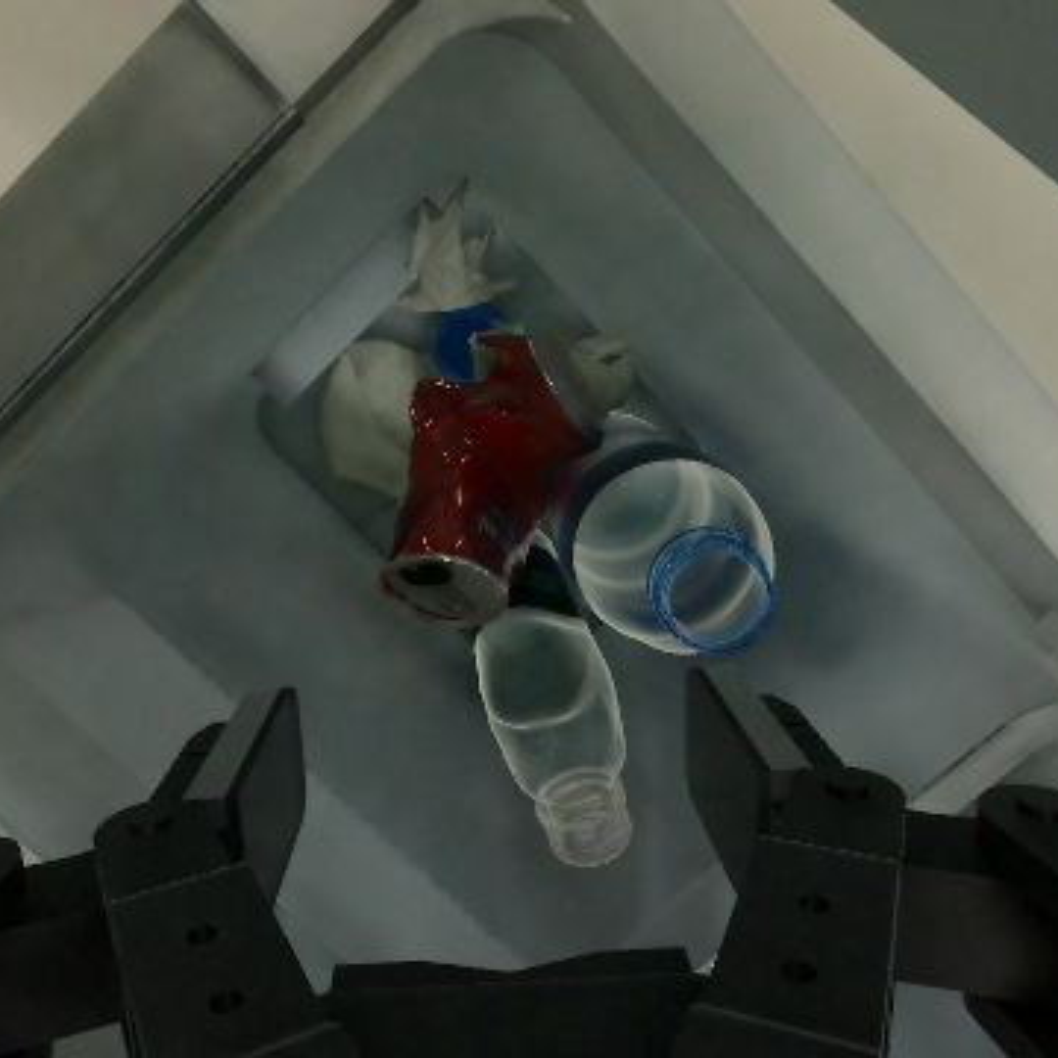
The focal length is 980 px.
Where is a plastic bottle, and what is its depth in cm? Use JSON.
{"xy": [677, 515], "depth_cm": 30.0}
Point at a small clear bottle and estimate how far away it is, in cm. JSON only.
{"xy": [527, 697], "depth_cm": 37.2}
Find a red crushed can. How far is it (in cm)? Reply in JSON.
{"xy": [462, 509], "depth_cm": 38.2}
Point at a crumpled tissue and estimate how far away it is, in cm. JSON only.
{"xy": [430, 239], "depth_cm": 36.4}
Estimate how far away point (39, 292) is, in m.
0.142
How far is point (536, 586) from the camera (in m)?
0.432
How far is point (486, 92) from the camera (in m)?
0.230
